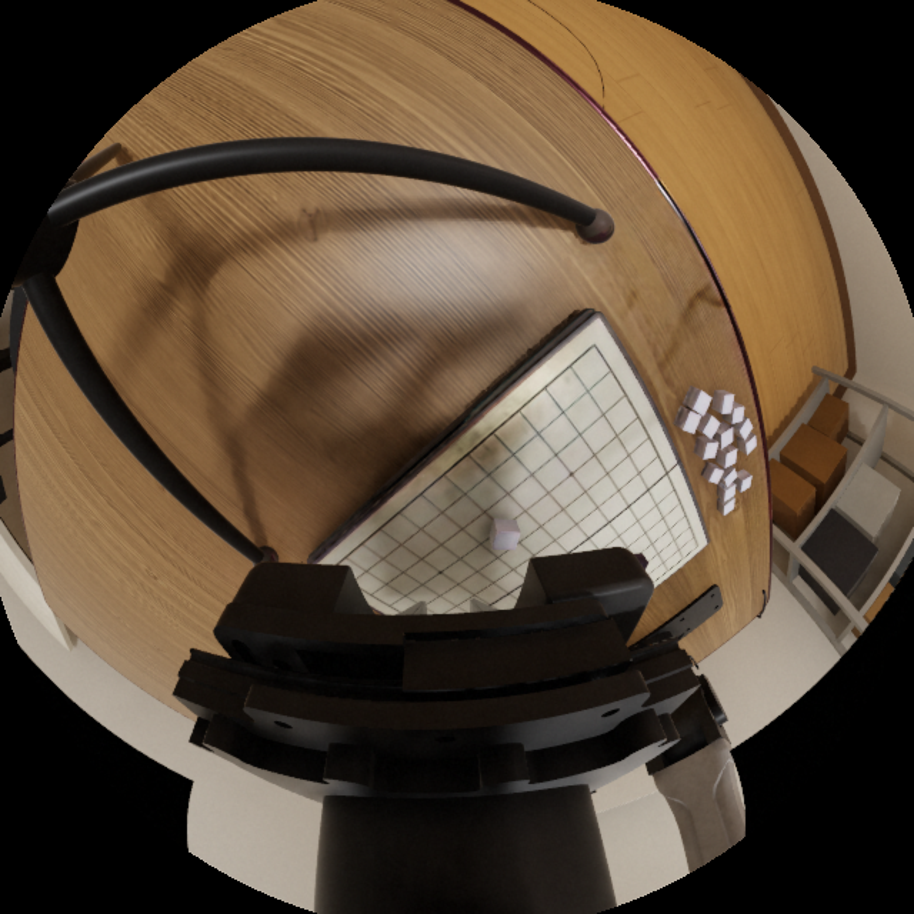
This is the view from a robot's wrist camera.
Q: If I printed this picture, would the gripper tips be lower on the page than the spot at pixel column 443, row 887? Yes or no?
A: no
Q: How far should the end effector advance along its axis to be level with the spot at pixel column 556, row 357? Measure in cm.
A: 1.7 centimeters
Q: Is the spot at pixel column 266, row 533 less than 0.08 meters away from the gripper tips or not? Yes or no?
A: no
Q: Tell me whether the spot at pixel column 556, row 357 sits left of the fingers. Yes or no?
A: no
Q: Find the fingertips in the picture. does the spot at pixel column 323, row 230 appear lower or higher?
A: higher
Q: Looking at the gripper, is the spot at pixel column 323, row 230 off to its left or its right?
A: left
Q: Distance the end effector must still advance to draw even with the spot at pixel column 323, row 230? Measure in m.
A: 0.029 meters
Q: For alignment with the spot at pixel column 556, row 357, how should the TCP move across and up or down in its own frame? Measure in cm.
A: right 4.4 centimeters, up 11.6 centimeters
